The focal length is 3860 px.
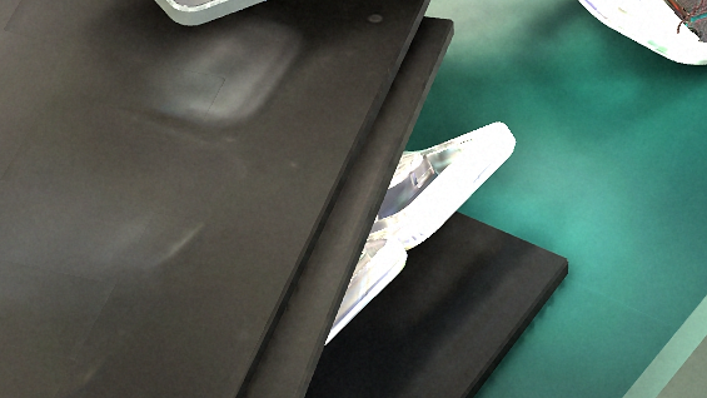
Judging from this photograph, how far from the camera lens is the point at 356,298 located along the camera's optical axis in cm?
145.7

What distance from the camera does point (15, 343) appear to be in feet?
4.60

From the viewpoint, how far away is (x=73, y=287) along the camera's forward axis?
1426mm

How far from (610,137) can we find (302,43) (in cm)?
15.3

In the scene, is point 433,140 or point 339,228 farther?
point 433,140

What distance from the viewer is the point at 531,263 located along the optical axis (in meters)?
1.55

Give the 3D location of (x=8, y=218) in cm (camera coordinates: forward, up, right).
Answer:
(145.6, -0.7, -13.0)

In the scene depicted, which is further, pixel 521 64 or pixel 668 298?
pixel 521 64

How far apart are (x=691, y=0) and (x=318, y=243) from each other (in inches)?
11.18

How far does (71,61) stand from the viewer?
5.026 feet

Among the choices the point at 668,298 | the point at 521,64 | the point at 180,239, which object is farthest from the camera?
the point at 521,64

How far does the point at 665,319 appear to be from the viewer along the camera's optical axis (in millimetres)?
1541

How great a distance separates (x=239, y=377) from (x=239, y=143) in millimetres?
136

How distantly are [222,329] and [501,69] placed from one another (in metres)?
0.29

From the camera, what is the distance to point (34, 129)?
1.50 meters

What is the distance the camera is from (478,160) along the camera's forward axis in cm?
150.9

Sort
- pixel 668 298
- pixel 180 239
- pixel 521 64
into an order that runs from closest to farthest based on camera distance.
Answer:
pixel 180 239 < pixel 668 298 < pixel 521 64

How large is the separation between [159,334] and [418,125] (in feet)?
0.83

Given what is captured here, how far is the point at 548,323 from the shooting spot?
153.9cm

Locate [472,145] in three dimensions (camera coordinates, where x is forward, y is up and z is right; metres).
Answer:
(1.523, 0.021, 0.047)

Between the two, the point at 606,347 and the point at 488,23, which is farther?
the point at 488,23

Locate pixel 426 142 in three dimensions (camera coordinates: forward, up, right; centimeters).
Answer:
(161.7, 2.4, 3.0)

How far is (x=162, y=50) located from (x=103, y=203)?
99mm
